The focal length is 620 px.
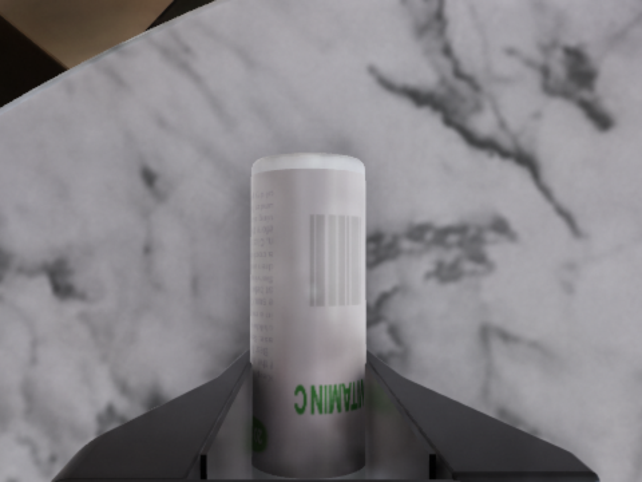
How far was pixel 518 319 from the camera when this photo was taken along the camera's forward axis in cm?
18.4

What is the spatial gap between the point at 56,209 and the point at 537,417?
15.3 cm

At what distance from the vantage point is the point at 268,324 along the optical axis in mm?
141

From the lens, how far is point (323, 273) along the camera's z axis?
0.14m

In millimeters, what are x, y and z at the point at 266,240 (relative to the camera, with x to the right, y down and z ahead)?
(-13, 0, 142)

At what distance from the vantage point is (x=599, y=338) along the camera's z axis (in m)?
0.18

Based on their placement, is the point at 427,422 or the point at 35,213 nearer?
the point at 427,422

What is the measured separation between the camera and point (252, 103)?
18.2 centimetres

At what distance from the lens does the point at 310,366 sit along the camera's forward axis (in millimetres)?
138

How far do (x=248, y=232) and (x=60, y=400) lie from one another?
74mm

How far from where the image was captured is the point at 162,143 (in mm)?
180

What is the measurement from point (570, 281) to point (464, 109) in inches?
2.34

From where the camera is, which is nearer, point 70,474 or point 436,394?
point 70,474

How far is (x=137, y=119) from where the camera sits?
18.0cm

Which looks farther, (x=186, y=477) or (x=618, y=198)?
(x=618, y=198)

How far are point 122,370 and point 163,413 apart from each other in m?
0.08

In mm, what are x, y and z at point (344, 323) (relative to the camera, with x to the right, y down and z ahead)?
(5, 19, 141)

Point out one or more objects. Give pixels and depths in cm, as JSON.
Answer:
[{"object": "small white tube", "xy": [310, 413], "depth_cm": 13.7}]
